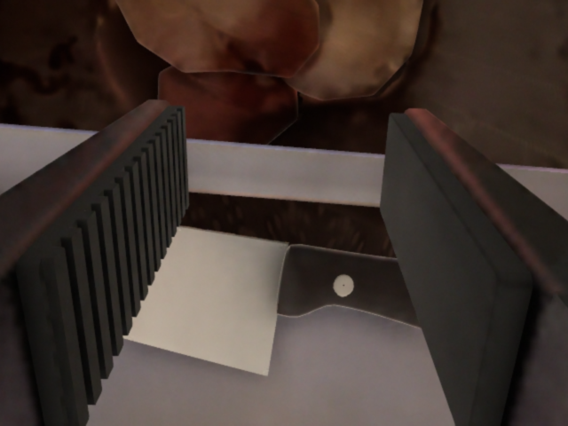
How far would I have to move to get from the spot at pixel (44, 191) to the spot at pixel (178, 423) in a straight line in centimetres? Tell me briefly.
Roughly 13.0 cm in a straight line.
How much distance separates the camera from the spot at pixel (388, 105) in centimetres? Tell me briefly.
32.9 cm or so.
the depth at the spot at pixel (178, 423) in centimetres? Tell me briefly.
The depth is 17.1 cm.
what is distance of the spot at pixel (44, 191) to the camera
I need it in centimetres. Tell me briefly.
I'd estimate 6.1 cm.
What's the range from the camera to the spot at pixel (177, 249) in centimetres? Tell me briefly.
16.1 cm or so.
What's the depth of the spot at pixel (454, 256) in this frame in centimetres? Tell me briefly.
Looks like 6.1 cm.
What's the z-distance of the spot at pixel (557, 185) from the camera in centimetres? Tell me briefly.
Roughly 16.5 cm.
